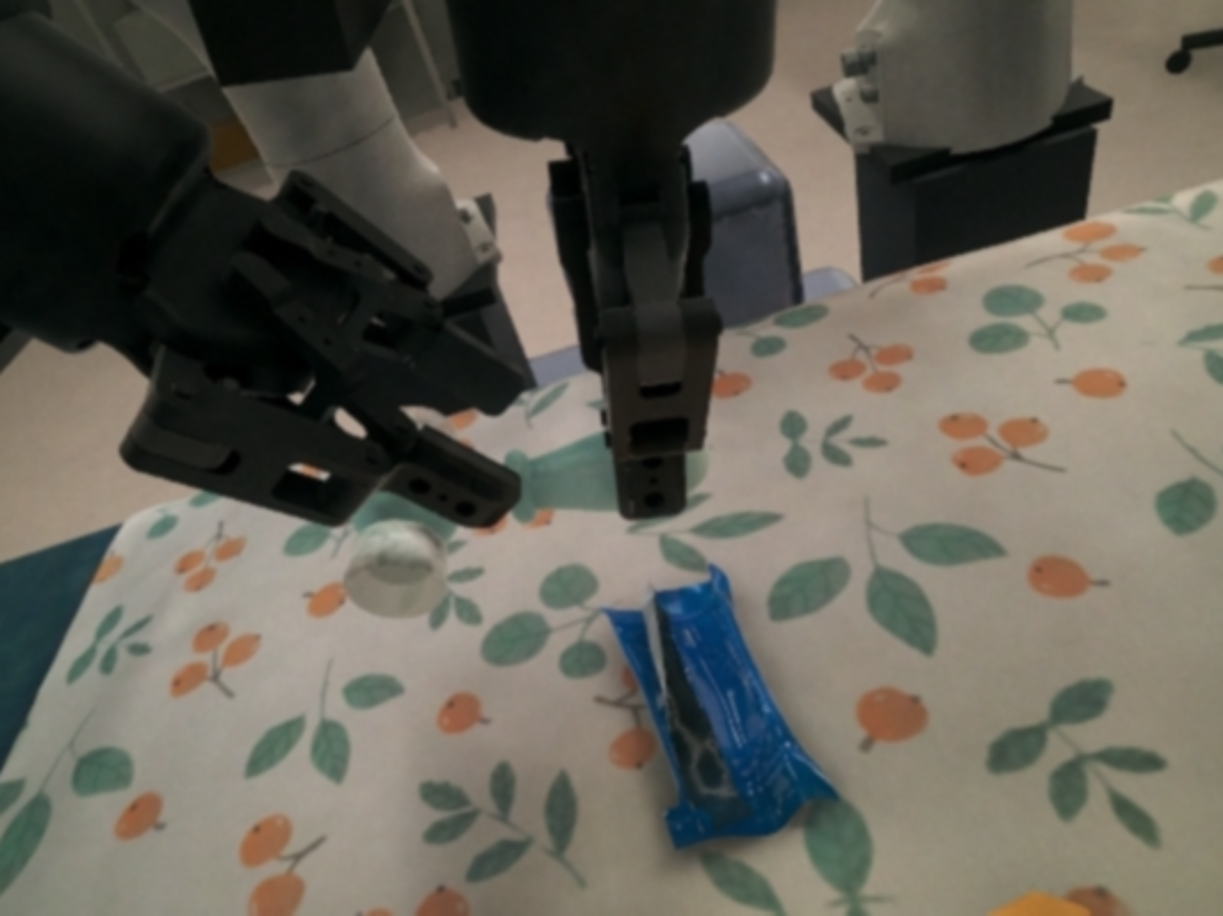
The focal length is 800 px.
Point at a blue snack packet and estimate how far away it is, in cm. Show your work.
Pixel: (661, 643)
Opposite edges: (644, 588), (762, 835)
Span in pixels = sqrt((762 - 644)^2 + (835 - 588)^2) = 274 px
Real span: about 11.0 cm
Depth = focal length * real span / span in pixels = 800 * 11.0 / 274 = 32.1 cm
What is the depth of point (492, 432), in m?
0.53
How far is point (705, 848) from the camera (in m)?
0.30
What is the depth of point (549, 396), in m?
0.55
